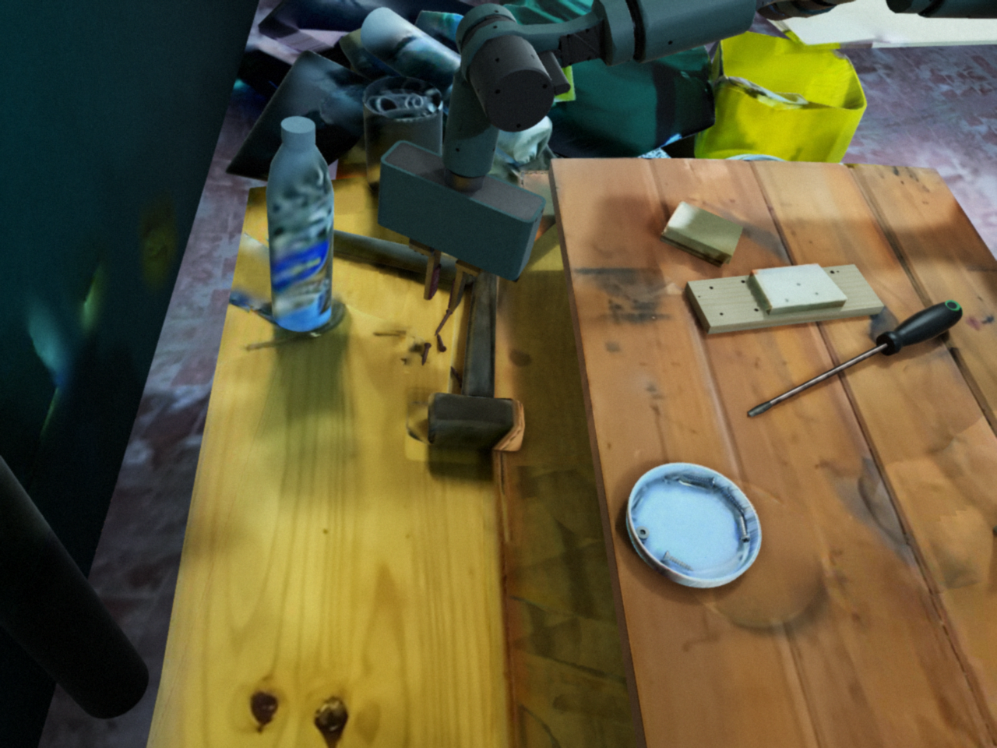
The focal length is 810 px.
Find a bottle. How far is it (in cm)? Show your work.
Pixel: (297, 239)
Edge pixels: (267, 224), (334, 224)
Span in pixels = 334 - 267 = 67 px
Actual span: about 6.3 cm
Depth = focal length * actual span / span in pixels = 810 * 6.3 / 67 = 76.2 cm
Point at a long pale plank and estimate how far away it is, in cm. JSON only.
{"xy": [743, 312], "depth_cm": 73.7}
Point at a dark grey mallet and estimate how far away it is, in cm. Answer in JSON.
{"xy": [477, 428], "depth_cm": 77.2}
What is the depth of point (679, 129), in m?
1.002
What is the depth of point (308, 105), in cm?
107.9
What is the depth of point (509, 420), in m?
0.775
